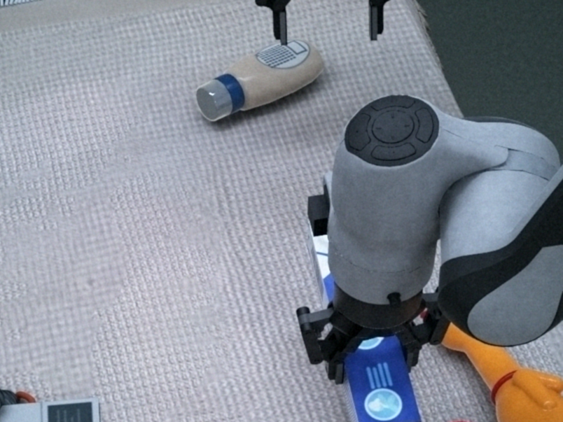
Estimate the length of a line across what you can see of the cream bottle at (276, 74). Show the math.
Real size ≈ 6.2 cm
Endpoints: (264, 47), (286, 95)
Size in the image = √((286 − 264)² + (95 − 47)²) = 53 px
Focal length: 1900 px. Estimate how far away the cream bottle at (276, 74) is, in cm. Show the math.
Depth = focal length × real size / size in the image = 1900 × 6.2 / 53 = 222.3 cm
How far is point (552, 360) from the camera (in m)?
1.816
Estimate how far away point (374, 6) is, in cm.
192.5
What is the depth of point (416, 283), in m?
1.530
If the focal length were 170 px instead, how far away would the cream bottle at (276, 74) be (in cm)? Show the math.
Depth = focal length × real size / size in the image = 170 × 6.2 / 53 = 19.9 cm
